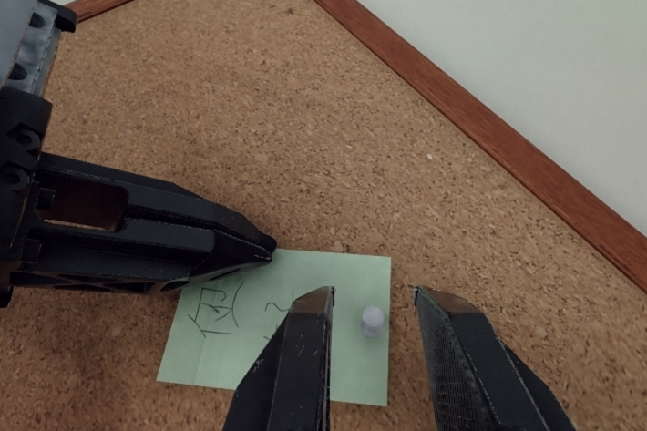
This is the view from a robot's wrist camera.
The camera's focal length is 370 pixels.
- What's the horizontal offset of the spot at column 243, row 17 from the tool tip in this view, in inches?
- Just about 2.6 inches to the left.
- If we only count the gripper's forward direction, how far is the white pushpin from the fingertips, in inches?
- Roughly 0.6 inches ahead of the tips.
- To grab the spot at column 500, row 318, do I steer left or right?
- Right for the spot at column 500, row 318.
- Please report the left/right offset of the spot at column 141, row 18 from the gripper. Answer in inches.
- I'd say 5.0 inches to the left.
- Estimate how far from the lens the spot at column 500, row 318 is. Answer in inches.
- Its depth is about 5.3 inches.
- Looking down the gripper's axis, how far ahead of the tips is the spot at column 243, row 17, in inches?
- About 5.9 inches along the axis.
